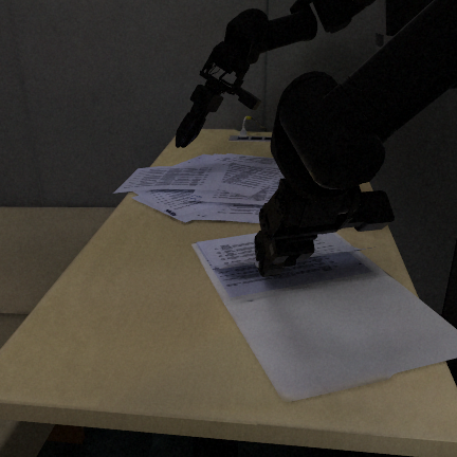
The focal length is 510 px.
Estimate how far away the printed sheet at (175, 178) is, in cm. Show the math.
Physical span ~ 26.5 cm
Edges: (126, 180), (223, 177)
Span in pixels = sqrt((223 - 126)**2 + (180 - 177)**2) = 97 px
Depth = focal length * physical span / span in pixels = 510 * 26.5 / 97 = 139.3 cm
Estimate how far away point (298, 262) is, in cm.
91.9
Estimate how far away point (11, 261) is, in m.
1.656
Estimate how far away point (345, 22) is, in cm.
136.4
